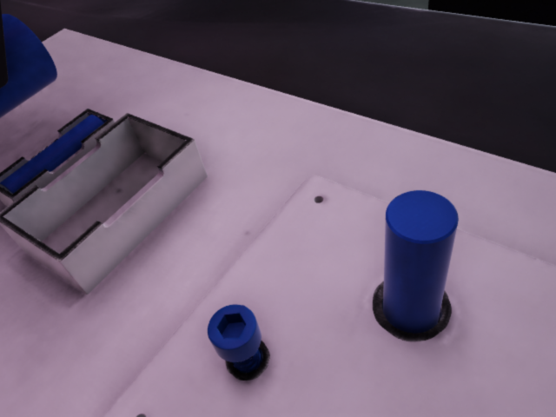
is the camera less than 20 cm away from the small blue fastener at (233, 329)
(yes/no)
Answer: yes
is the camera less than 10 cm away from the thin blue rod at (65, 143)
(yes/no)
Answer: no
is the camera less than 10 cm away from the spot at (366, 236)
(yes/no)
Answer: no
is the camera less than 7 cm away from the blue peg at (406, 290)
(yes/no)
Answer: no
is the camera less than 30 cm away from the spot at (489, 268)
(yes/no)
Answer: yes
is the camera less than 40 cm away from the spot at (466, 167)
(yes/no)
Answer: yes
